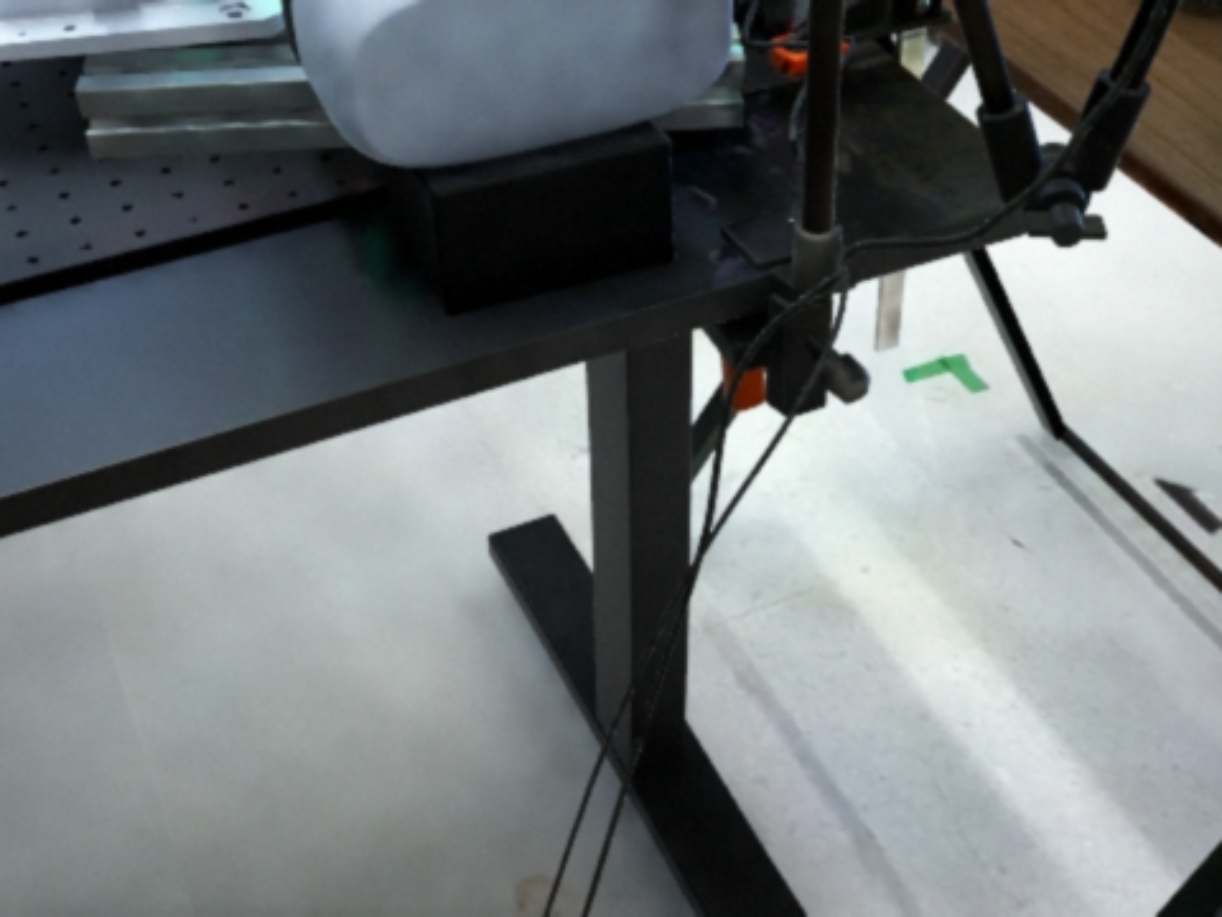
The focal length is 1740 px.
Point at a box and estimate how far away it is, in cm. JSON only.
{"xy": [510, 215], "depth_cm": 78.1}
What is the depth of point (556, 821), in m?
1.464
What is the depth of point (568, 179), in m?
0.783
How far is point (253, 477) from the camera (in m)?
1.800
